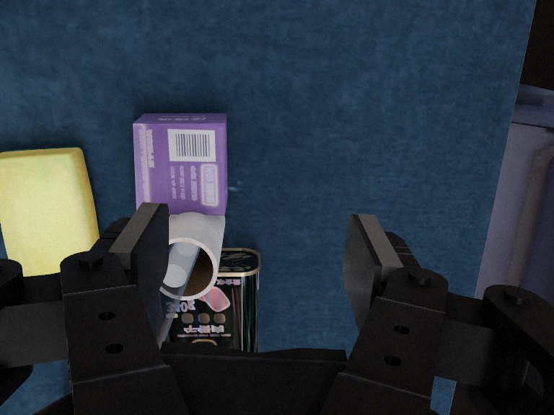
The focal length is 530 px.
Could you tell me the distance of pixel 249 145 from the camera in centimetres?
43.2

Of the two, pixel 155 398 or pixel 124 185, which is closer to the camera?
pixel 155 398

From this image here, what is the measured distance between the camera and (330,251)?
18.42 inches

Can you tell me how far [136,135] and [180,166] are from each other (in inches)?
1.50

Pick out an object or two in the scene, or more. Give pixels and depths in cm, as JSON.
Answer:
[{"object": "purple box", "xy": [190, 171], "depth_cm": 39.0}]

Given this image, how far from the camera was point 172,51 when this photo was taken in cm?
40.5

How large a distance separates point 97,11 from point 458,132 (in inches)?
11.75

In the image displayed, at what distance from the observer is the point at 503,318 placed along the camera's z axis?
102 mm

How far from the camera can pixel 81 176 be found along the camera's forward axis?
404 mm

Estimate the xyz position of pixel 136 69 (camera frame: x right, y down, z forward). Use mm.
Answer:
(-108, -106, 408)

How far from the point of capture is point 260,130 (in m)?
0.429

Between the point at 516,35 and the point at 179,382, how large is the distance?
42.5 centimetres

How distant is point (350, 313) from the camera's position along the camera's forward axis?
489mm

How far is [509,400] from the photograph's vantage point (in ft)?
0.354

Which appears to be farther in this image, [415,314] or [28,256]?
[28,256]

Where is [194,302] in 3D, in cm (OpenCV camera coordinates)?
(-6.6, 7.5, 42.2)

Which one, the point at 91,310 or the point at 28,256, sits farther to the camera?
the point at 28,256

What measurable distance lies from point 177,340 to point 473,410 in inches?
17.67
